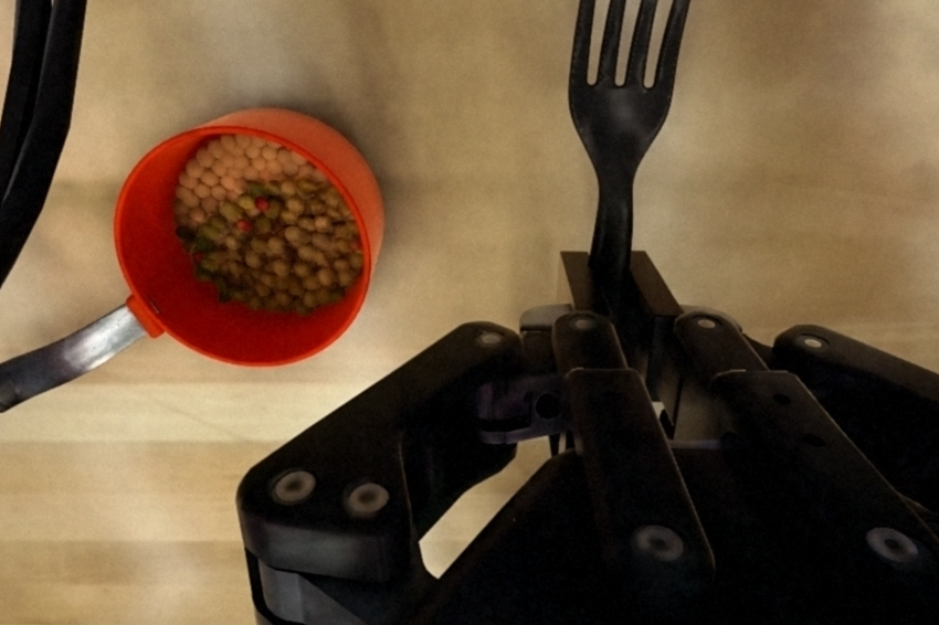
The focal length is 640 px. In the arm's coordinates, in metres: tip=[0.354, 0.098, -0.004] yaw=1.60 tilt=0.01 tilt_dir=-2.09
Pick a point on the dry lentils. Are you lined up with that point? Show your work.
Dry lentils: pixel (203, 182)
Where the gripper would land: (572, 227)
Error right in the picture ~ -0.117 m
Error up in the picture ~ 0.016 m
Picture right, in the arm's axes = (cos(yaw), sin(yaw)) = (cos(1.60), sin(1.60)) = (-0.029, 1.000)
Picture up, in the arm's axes = (-sin(yaw), cos(yaw)) = (-1.000, -0.029)
Move = error right * picture right + error up * picture up = -0.117 * (-0.029, 1.000) + 0.016 * (-1.000, -0.029) = (-0.013, -0.117) m
Goal = tip + move = (0.354, 0.098) + (-0.013, -0.117) = (0.341, -0.019) m
Distance to move = sqrt((-0.013)**2 + (-0.117)**2) = 0.118 m
Lined up (within 0.02 m)? 0.118 >= 0.02, so no
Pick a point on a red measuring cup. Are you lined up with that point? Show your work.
Red measuring cup: pixel (148, 183)
Where the gripper would land: (572, 227)
Error right in the picture ~ -0.126 m
Error up in the picture ~ 0.021 m
Picture right, in the arm's axes = (cos(yaw), sin(yaw)) = (cos(1.60), sin(1.60)) = (-0.029, 1.000)
Picture up, in the arm's axes = (-sin(yaw), cos(yaw)) = (-1.000, -0.029)
Move = error right * picture right + error up * picture up = -0.126 * (-0.029, 1.000) + 0.021 * (-1.000, -0.029) = (-0.017, -0.127) m
Goal = tip + move = (0.354, 0.098) + (-0.017, -0.127) = (0.337, -0.029) m
Distance to move = sqrt((-0.017)**2 + (-0.127)**2) = 0.128 m
Lined up (within 0.02 m)? 0.128 >= 0.02, so no
